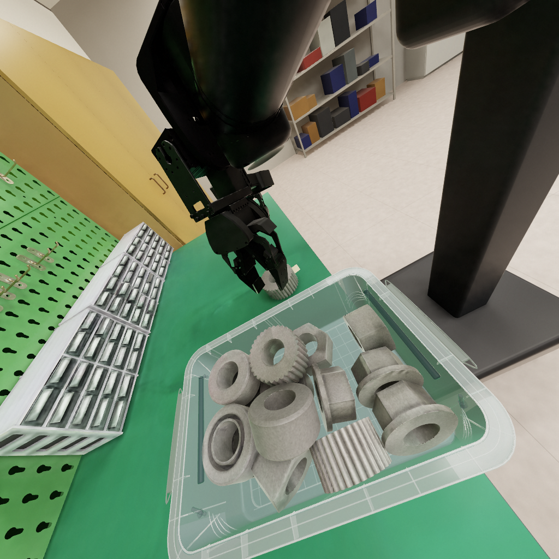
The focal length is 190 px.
Does the white drawer cabinet located at (72, 406) appear deeper in the image than point (121, 209)?
=> no
Please determine how far apart point (15, 522) and the white drawer cabinet located at (72, 406) are. Give it in meters.
=> 0.226m
Can you see whether point (361, 376) or point (538, 379) is farther from the camera?
=> point (538, 379)
